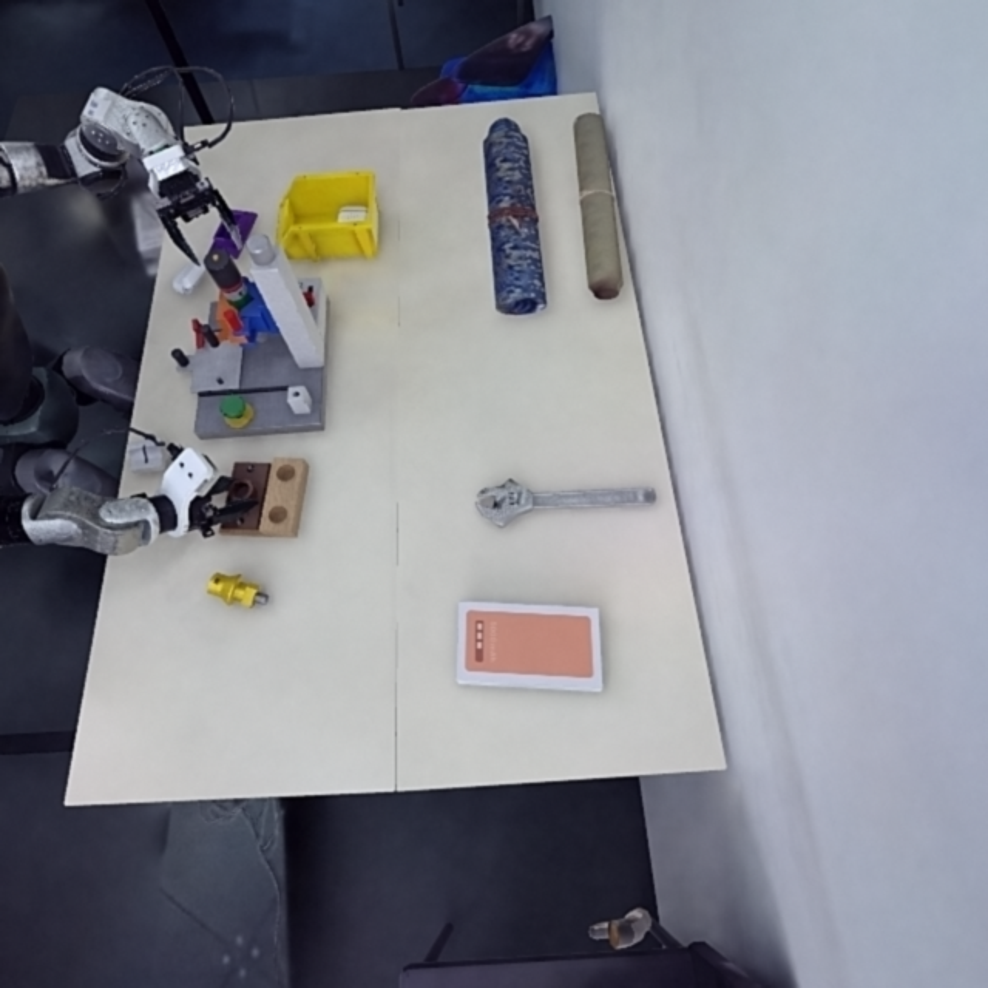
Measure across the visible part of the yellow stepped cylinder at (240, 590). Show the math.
Physical size ≈ 6.7 cm
Edges: (206, 588), (259, 592)
Apparent size = √((259 − 206)² + (592 − 588)²) = 53 px
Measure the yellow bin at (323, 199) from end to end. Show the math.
Physical size ≈ 17.1 cm
Edges: (278, 219), (377, 214)
Apparent size = √((377 − 278)² + (219 − 214)²) = 99 px
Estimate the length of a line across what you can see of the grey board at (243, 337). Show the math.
Physical size ≈ 20.1 cm
Edges: (196, 337), (328, 337)
Apparent size = 328 − 196 = 132 px
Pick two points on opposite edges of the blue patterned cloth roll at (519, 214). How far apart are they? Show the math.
Physical size ≈ 8.3 cm
Edges: (488, 218), (537, 213)
Apparent size = √((537 − 488)² + (218 − 213)²) = 49 px
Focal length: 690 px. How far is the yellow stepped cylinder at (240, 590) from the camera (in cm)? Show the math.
Depth = focal length × physical size / apparent size = 690 × 6.7 / 53 = 87.2 cm
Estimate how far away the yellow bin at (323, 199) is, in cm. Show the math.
Depth = focal length × physical size / apparent size = 690 × 17.1 / 99 = 119.2 cm
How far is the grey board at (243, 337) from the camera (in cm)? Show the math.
Depth = focal length × physical size / apparent size = 690 × 20.1 / 132 = 105.1 cm
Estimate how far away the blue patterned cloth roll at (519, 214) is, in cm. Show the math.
Depth = focal length × physical size / apparent size = 690 × 8.3 / 49 = 116.9 cm
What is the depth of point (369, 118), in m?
1.310
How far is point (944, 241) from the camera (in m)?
0.386
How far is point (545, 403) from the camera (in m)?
1.042
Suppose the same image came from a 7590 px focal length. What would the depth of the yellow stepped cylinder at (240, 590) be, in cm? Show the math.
Depth = focal length × physical size / apparent size = 7590 × 6.7 / 53 = 959.5 cm
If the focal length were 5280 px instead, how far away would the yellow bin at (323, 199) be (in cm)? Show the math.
Depth = focal length × physical size / apparent size = 5280 × 17.1 / 99 = 912.0 cm
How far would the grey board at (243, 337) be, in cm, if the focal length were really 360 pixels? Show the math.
Depth = focal length × physical size / apparent size = 360 × 20.1 / 132 = 54.8 cm
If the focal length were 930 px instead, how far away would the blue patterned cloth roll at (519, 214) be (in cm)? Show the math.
Depth = focal length × physical size / apparent size = 930 × 8.3 / 49 = 157.5 cm
